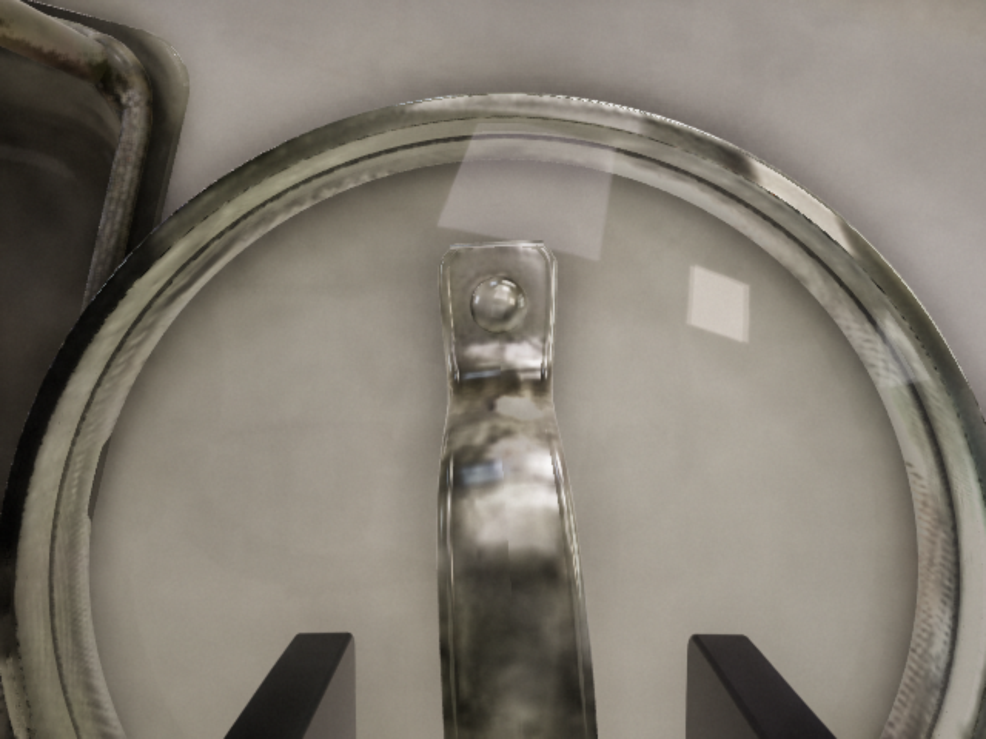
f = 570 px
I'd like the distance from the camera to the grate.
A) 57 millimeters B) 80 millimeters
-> B) 80 millimeters
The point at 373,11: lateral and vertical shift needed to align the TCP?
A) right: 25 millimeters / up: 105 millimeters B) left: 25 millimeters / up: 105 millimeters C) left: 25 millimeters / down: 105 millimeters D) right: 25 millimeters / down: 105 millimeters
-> B) left: 25 millimeters / up: 105 millimeters
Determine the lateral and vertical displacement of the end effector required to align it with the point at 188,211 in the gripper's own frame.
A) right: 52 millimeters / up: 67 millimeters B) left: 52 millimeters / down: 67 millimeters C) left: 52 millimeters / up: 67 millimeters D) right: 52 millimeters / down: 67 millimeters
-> C) left: 52 millimeters / up: 67 millimeters
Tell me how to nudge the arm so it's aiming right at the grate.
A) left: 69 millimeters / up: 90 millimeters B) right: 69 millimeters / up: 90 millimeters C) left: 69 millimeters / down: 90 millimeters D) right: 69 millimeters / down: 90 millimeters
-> A) left: 69 millimeters / up: 90 millimeters
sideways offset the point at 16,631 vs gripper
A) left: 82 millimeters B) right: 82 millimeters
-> A) left: 82 millimeters
